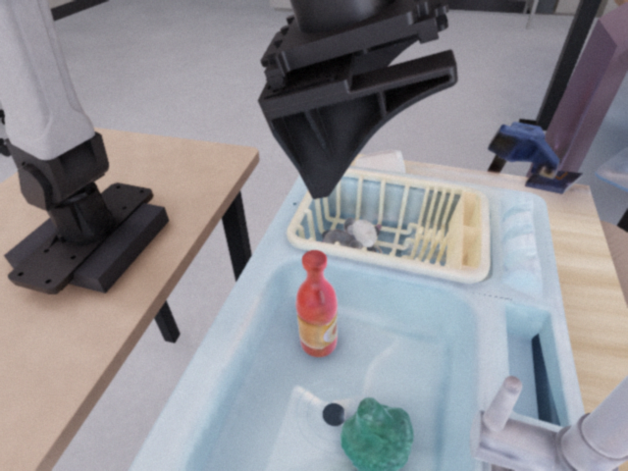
<question>Estimate the camera's range to the yellow dish rack at (470, 248). (in cm)</question>
<answer>41.2</answer>
<question>Straight-line distance, the green toy broccoli at (381, 439) to the blue clamp at (524, 137)? (in cm)</question>
<answer>45.3</answer>
<question>How far back from the lens is the green toy broccoli at (381, 439)? (in cm)</question>
<answer>26.9</answer>
